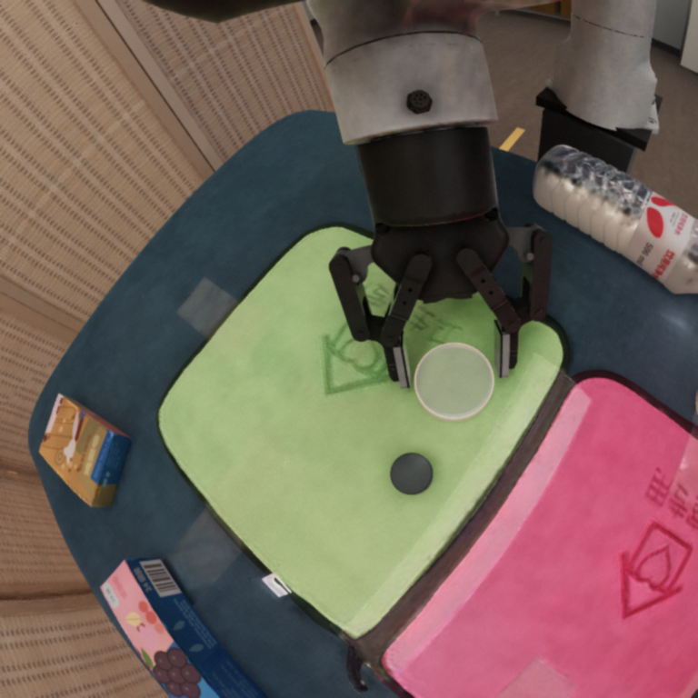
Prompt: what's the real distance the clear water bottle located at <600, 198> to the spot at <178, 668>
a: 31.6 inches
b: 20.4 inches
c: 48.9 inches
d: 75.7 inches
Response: b: 20.4 inches

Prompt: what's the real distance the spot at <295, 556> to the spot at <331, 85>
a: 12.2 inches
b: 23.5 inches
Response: a: 12.2 inches

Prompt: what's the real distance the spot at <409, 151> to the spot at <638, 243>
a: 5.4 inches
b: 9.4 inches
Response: b: 9.4 inches

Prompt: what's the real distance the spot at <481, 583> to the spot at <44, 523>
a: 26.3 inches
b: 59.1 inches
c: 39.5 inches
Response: c: 39.5 inches

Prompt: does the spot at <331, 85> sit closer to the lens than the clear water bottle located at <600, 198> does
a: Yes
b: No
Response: a: Yes

